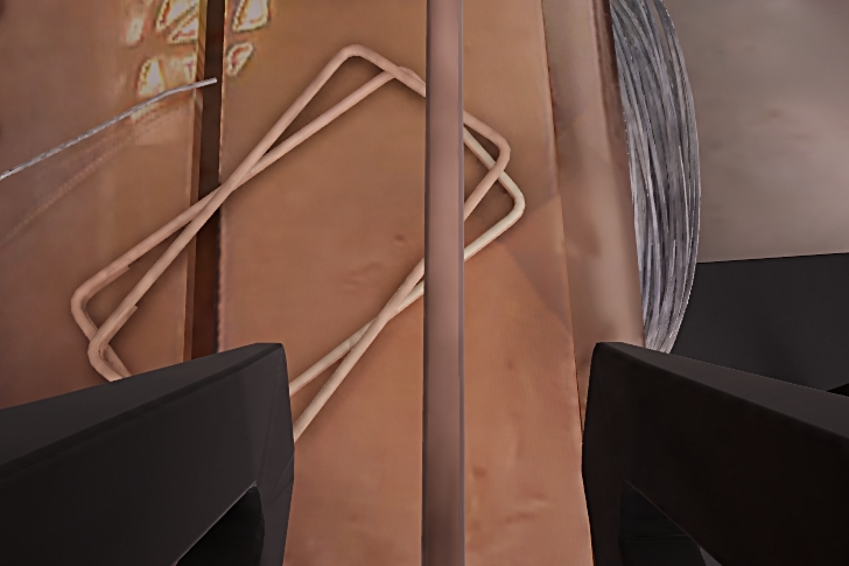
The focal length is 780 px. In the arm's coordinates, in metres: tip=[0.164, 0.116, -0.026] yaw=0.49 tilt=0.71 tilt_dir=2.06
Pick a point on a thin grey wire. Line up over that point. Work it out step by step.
Thin grey wire: pixel (25, 165)
Going straight down, the gripper lands at: (436, 430)
Gap right in the image ≈ -0.166 m
Gap up in the image ≈ 0.134 m
Image right, in the arm's axes = (cos(yaw), sin(yaw)) = (cos(0.49), sin(0.49)) = (0.882, 0.471)
Image up, in the arm's axes = (-sin(yaw), cos(yaw)) = (-0.471, 0.882)
Move = gap right · image right + gap up · image up = -0.166 · (0.882, 0.471) + 0.134 · (-0.471, 0.882) = (-0.210, 0.040) m
Target = tip + move = (0.164, 0.116) + (-0.210, 0.040) = (-0.046, 0.156) m
Distance to move = √((-0.210)² + 0.040²) = 0.214 m
Lined up before moving (within 0.02 m)? 0.214 ≥ 0.02, so no
